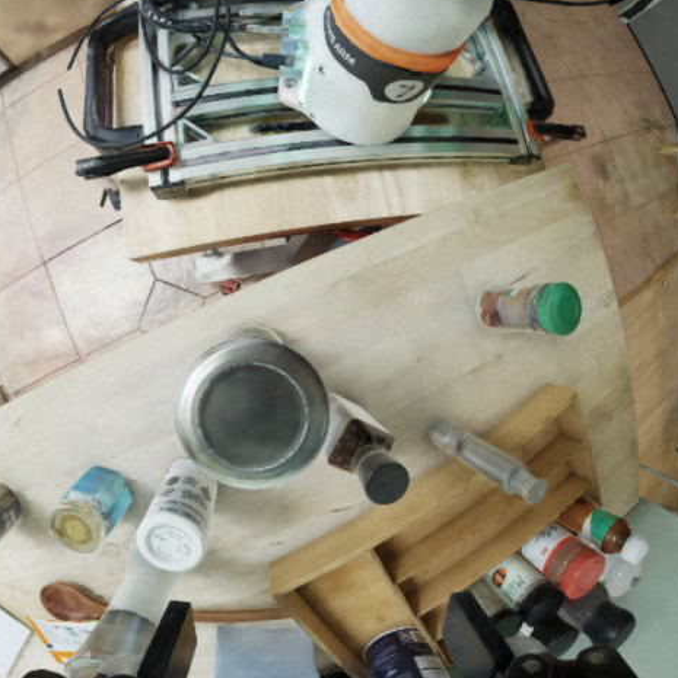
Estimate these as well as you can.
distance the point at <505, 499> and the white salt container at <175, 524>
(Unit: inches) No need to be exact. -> about 13 in
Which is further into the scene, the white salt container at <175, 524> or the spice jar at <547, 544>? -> the spice jar
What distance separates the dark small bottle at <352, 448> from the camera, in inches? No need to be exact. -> about 10 in
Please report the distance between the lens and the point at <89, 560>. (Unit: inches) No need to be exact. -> about 12 in
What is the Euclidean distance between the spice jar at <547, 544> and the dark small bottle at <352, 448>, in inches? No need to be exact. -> about 11 in
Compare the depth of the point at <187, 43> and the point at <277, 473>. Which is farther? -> the point at <187, 43>
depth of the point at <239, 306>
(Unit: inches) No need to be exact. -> about 13 in
